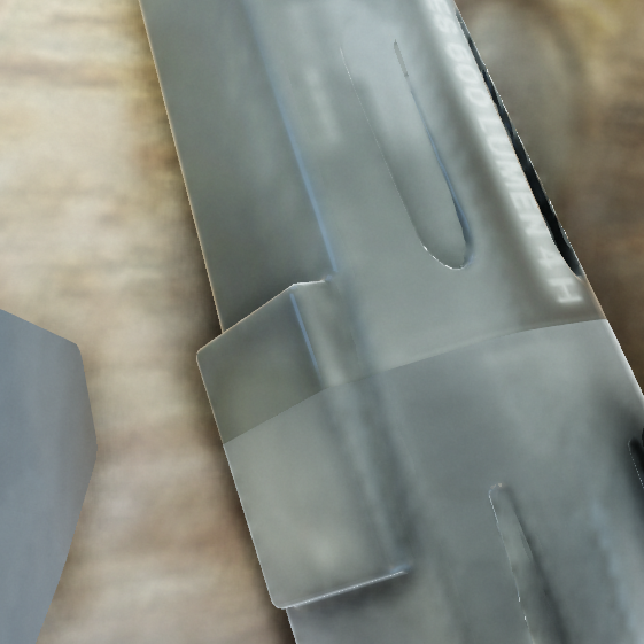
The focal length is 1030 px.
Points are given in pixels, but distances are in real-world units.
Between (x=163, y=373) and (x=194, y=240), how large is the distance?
15 millimetres

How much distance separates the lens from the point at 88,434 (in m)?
0.09

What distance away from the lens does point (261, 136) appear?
90 millimetres

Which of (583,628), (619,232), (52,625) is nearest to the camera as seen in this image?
(583,628)

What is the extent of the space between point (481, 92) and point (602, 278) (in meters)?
0.04

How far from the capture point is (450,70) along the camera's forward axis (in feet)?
0.31

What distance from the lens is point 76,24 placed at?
0.12 metres

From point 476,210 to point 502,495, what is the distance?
0.02 m

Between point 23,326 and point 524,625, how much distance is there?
0.137 feet

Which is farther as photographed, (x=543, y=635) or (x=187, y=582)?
(x=187, y=582)

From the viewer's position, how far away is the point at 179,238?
11.4 centimetres

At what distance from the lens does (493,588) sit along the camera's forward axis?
76 millimetres

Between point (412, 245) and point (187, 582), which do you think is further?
point (187, 582)

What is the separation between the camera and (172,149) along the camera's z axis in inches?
4.57

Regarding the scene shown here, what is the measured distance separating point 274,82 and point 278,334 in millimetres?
22

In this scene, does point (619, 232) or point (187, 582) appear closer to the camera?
point (187, 582)

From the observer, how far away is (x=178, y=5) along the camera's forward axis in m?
0.10

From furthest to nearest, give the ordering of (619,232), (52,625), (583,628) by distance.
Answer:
(619,232)
(52,625)
(583,628)

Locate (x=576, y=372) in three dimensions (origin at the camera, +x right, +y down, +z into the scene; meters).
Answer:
(0.021, 0.004, 0.086)

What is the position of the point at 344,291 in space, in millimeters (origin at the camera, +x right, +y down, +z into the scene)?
(2, -2, 83)

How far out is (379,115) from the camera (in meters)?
0.09

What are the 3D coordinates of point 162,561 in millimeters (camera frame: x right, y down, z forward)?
(-16, 24, 105)
